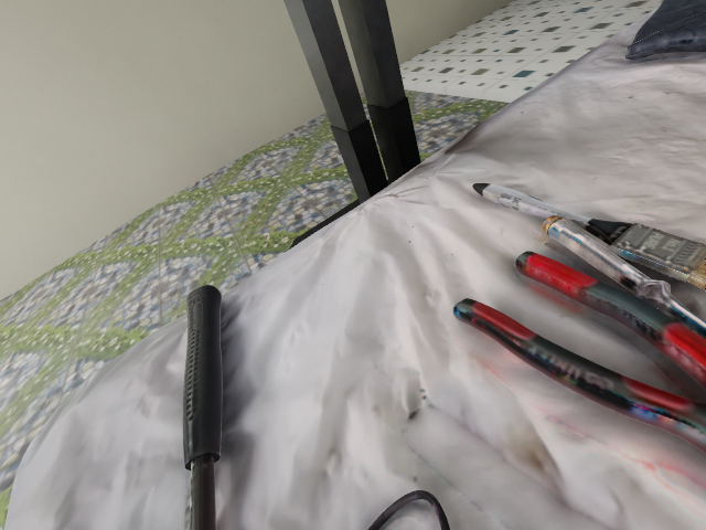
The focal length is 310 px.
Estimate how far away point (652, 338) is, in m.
0.141
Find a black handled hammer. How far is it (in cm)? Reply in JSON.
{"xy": [209, 416], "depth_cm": 17.9}
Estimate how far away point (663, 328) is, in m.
0.137
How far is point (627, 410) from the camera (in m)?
0.121
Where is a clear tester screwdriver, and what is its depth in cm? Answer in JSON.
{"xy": [559, 225], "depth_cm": 19.6}
